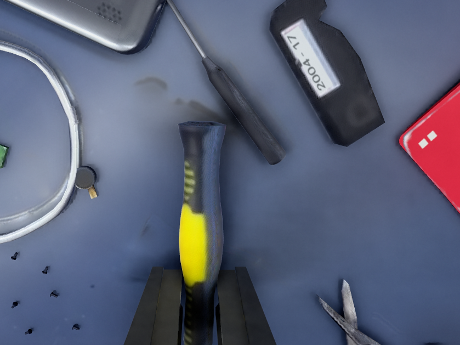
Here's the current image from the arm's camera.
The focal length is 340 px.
The lateral move that lines the hand up with the metal scissors at x=355, y=338 is 7 centimetres right.
Between the small round vibration motor at x=88, y=176 and the black speaker module at x=290, y=26, the end effector is closest to the small round vibration motor.
Distance from the claw tips to the small black screwdriver at x=246, y=111 is estimated at 8 centimetres.
